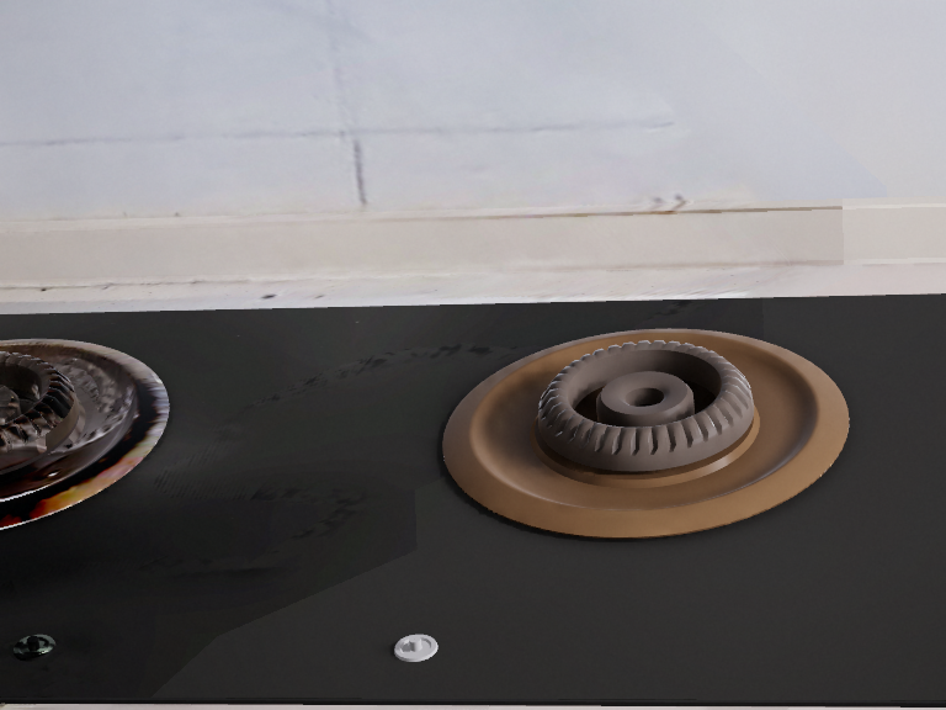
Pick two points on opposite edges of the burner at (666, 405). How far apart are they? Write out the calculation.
Actual size ≈ 11.8 cm
Endpoints: (539, 405), (753, 405)
Size in the image = 753 - 539 = 214 px
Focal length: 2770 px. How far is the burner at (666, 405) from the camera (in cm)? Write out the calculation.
Distance = focal length * actual size / size in the image = 2770 * 11.8 / 214 = 152.7 cm
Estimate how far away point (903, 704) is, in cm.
130.5
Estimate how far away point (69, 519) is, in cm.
152.5
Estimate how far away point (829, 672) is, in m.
1.330
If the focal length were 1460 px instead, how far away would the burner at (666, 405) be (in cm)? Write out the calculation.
Distance = focal length * actual size / size in the image = 1460 * 11.8 / 214 = 80.5 cm
